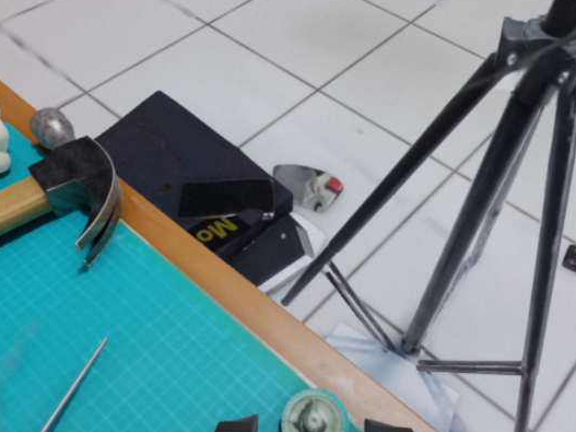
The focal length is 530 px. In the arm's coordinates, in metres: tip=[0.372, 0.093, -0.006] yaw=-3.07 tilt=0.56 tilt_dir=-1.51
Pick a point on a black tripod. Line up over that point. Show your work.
Black tripod: pixel (527, 58)
Spot straight below the gripper: (310, 425)
Offset right in the image ≈ 0.130 m
Offset up in the image ≈ 0.215 m
Image right, in the arm's axes = (cos(yaw), sin(yaw)) = (cos(-3.07), sin(-3.07)) = (-0.997, -0.072)
Image up, in the arm's axes = (-sin(yaw), cos(yaw)) = (0.072, -0.997)
Move = offset right × image right + offset up × image up = 0.130 × (-0.997, -0.072) + 0.215 × (0.072, -0.997) = (-0.114, -0.224) m
Target = tip + move = (0.372, 0.093) + (-0.114, -0.224) = (0.258, -0.131) m
Length of the move = √((-0.114)² + (-0.224)²) = 0.251 m
Lined up already (within 0.02 m)? 0.251 ≥ 0.02, so no
